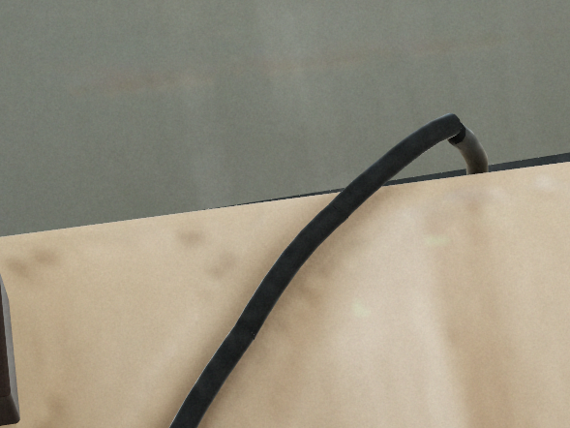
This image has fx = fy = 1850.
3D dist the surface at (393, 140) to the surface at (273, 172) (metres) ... 0.09
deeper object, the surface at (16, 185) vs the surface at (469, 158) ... surface at (16, 185)
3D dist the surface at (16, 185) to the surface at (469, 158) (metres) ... 0.87
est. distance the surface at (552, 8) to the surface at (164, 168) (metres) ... 0.32
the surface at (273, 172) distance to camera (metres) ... 1.32
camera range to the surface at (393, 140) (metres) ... 1.34
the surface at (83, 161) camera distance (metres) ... 1.33
